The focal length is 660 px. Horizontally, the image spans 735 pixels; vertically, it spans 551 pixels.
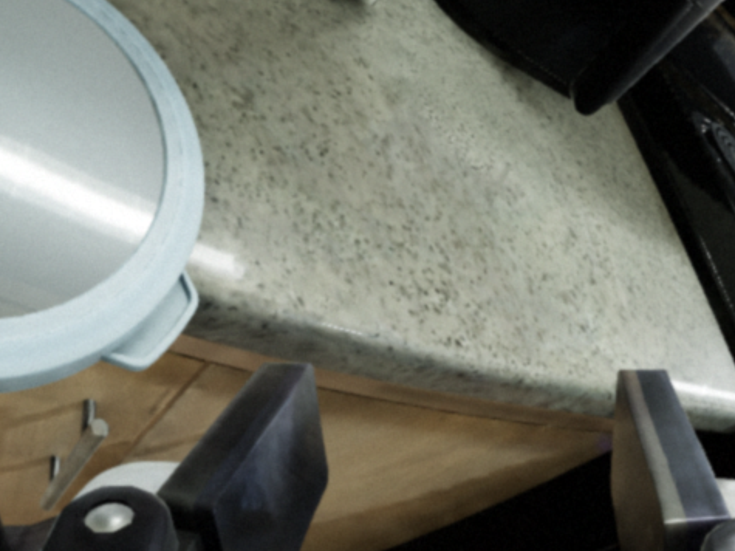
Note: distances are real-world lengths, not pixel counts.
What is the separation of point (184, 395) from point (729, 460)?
0.429 metres

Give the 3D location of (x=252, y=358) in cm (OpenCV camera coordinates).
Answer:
(-6.3, 4.6, 35.9)

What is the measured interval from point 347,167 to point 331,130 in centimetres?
2.4

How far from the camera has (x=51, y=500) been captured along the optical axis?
0.458 metres

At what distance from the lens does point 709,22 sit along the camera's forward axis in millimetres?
691

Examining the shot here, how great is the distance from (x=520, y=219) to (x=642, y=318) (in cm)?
12.2

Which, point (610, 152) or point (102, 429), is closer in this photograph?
point (102, 429)

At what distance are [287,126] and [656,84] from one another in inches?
19.76

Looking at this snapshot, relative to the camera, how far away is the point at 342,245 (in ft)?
0.979

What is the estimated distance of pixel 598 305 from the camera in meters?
0.410

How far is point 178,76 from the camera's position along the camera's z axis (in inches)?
11.29

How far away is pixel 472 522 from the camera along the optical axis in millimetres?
725

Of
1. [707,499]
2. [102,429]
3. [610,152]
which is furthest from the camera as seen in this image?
[610,152]

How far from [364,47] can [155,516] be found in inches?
15.11

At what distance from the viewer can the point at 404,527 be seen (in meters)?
0.727

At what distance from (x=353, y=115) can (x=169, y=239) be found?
0.539ft

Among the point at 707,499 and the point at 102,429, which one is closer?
the point at 707,499

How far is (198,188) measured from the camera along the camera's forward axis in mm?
246

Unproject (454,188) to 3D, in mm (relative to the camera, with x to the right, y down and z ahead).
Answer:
(50, -51, 381)

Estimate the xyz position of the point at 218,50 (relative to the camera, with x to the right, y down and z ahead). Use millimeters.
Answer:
(-78, -108, 313)

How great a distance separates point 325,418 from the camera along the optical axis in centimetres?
43.6

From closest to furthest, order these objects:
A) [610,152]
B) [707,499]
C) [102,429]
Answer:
[707,499] → [102,429] → [610,152]
